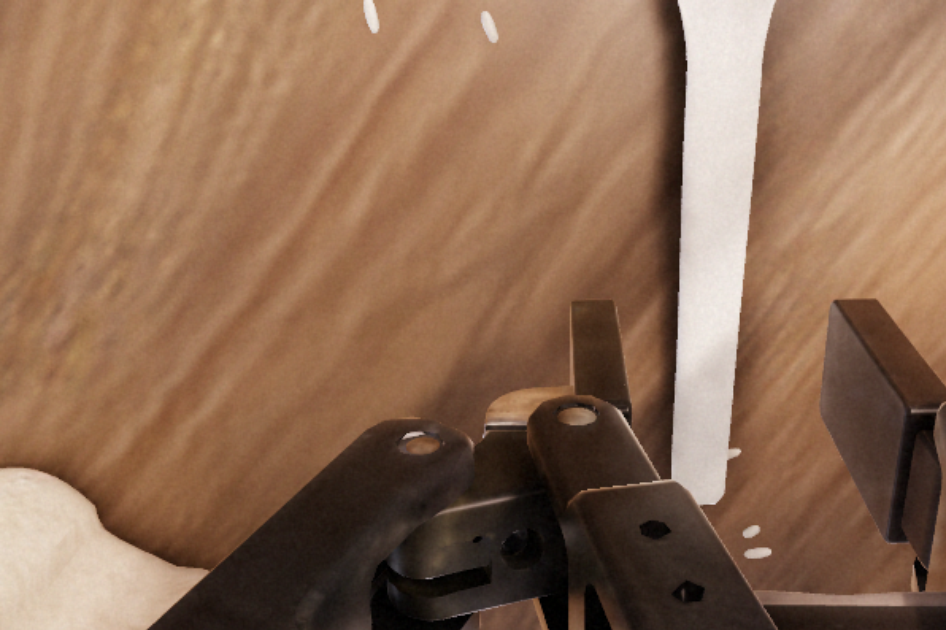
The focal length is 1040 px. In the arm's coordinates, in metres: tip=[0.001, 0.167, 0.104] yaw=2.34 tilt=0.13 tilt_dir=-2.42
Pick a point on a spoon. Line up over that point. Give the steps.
Spoon: pixel (713, 292)
Spot straight below the gripper: (697, 315)
Offset right in the image ≈ 0.003 m
Offset up in the image ≈ 0.004 m
Image right, in the arm's axes = (cos(yaw), sin(yaw)) = (cos(2.34), sin(2.34)) = (-0.696, 0.718)
Image up, in the arm's axes = (-sin(yaw), cos(yaw)) = (-0.718, -0.696)
Move = offset right * image right + offset up * image up = 0.003 * (-0.696, 0.718) + 0.004 * (-0.718, -0.696) = (-0.005, -0.001) m
Goal = tip + move = (0.001, 0.167) + (-0.005, -0.001) = (-0.004, 0.166) m
Distance to move = sqrt((-0.005)^2 + (-0.001)^2) = 0.005 m
Lined up already (within 0.02 m)? 0.005 < 0.02, so yes
